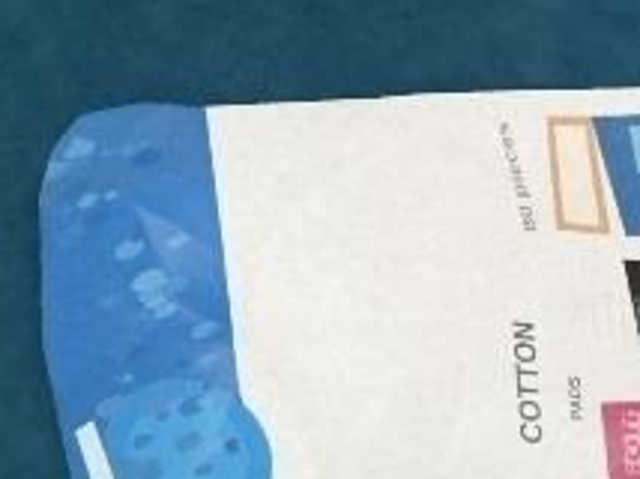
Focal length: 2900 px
What is the Euclidean distance between the surface at 548,103 and the surface at 596,1?
38 mm

Please tell me the depth of the surface at 441,372 as seen from the camera.
743 mm

Could you check if the surface at 142,339 is closer to the camera than 400 mm? Yes or no?
no

